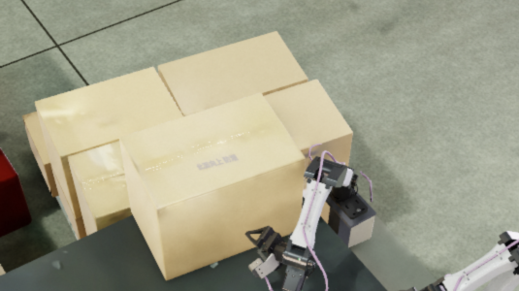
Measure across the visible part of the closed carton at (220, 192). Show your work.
Real span ≈ 43.7 cm
Opposite edges: (191, 114), (243, 251)
Apparent span = √((243 − 191)² + (251 − 114)²) = 147 px
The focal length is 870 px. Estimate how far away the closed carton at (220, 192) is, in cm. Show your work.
Depth = focal length × real span / apparent span = 870 × 43.7 / 147 = 258.6 cm
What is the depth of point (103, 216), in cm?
276.2
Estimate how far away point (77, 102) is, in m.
3.049
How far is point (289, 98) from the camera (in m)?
3.138
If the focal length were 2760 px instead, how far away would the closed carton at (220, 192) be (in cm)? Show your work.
Depth = focal length × real span / apparent span = 2760 × 43.7 / 147 = 820.5 cm
